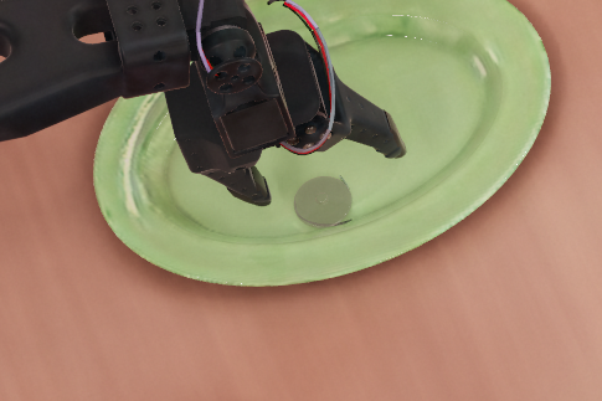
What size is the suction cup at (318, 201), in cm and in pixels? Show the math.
Physical span ≈ 2.7 cm
Opposite edges: (294, 203), (352, 200)
Span in pixels = √((352 - 294)² + (203 - 200)²) = 58 px
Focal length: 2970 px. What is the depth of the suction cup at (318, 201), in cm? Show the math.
Distance = focal length × physical span / span in pixels = 2970 × 2.7 / 58 = 138.3 cm
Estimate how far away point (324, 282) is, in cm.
138.2
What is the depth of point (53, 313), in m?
1.392
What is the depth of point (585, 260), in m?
1.371
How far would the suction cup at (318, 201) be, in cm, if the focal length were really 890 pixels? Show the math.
Distance = focal length × physical span / span in pixels = 890 × 2.7 / 58 = 41.4 cm
